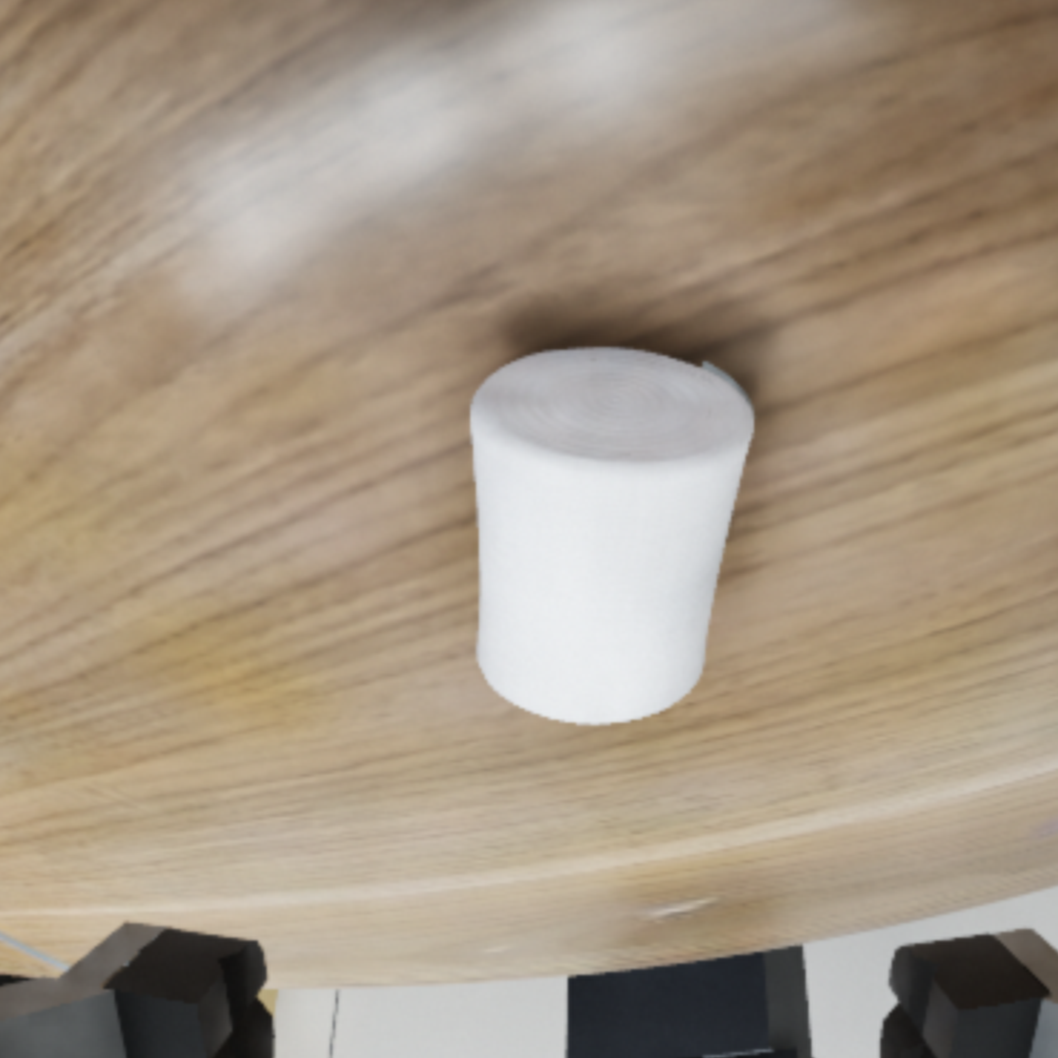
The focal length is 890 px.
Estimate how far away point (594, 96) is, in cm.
9.0
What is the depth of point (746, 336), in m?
0.114
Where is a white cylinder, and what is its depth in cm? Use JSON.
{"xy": [635, 474], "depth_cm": 9.8}
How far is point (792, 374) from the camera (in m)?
0.118
